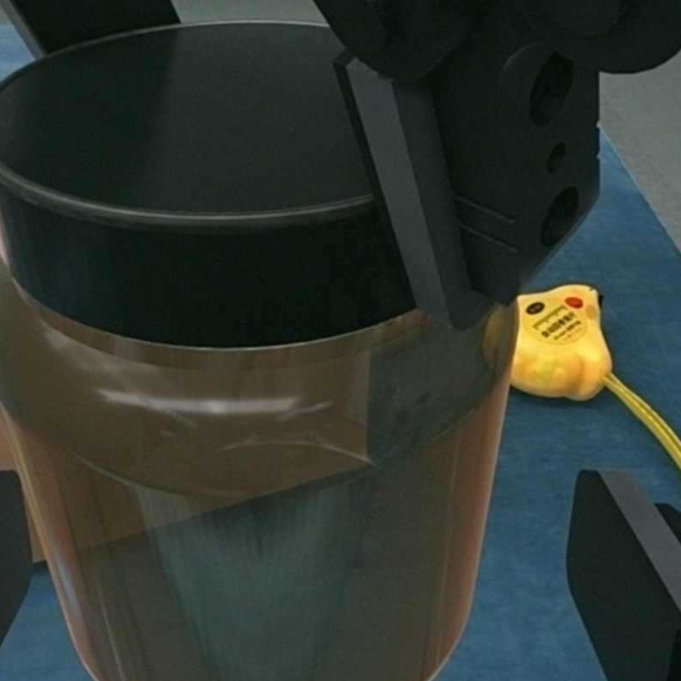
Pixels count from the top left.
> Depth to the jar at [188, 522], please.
98 mm
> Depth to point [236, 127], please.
99 mm
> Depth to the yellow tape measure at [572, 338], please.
469 mm
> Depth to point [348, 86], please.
71 mm
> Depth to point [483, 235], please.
82 mm
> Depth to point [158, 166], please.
91 mm
